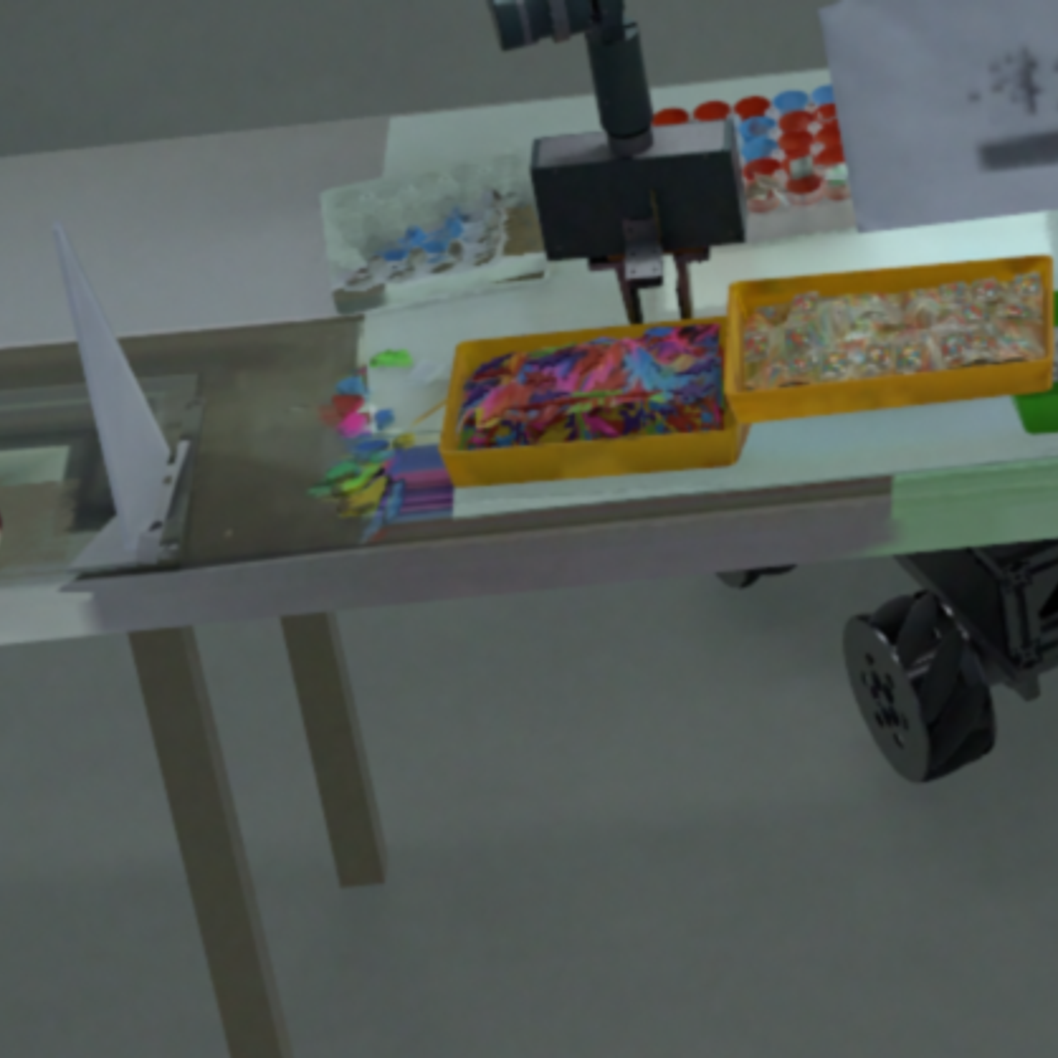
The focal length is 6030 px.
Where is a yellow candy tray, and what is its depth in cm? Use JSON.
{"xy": [740, 294], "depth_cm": 450.0}
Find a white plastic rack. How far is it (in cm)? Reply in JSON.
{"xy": [403, 259], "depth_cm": 470.0}
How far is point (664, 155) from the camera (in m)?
4.46
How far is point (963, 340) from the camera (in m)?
4.39
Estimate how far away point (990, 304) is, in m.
4.45
